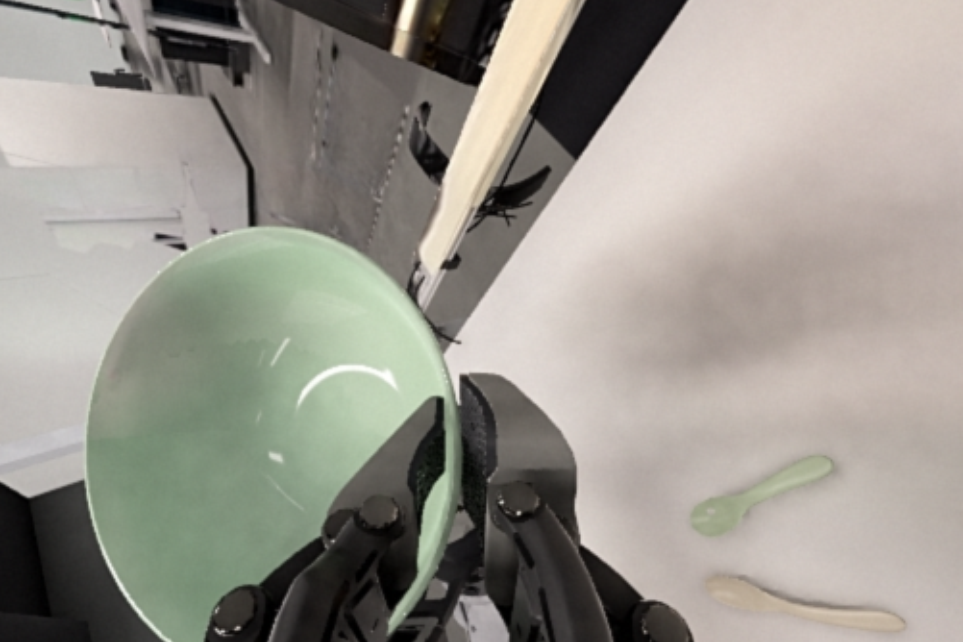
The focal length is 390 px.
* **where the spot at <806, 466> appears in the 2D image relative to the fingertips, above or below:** Below.
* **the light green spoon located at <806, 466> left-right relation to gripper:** Right.
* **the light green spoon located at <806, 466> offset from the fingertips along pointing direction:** 5 inches.
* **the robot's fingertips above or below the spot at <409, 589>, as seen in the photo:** Above.
